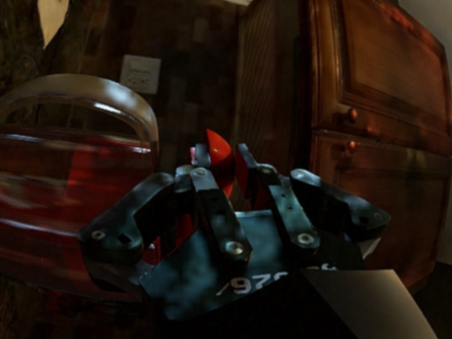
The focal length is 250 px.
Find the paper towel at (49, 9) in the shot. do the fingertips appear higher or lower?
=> lower
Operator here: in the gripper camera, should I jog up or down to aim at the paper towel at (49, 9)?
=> up
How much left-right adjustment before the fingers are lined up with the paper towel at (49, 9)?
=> 27.5 cm to the left
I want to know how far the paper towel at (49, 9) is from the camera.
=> approx. 38.5 cm
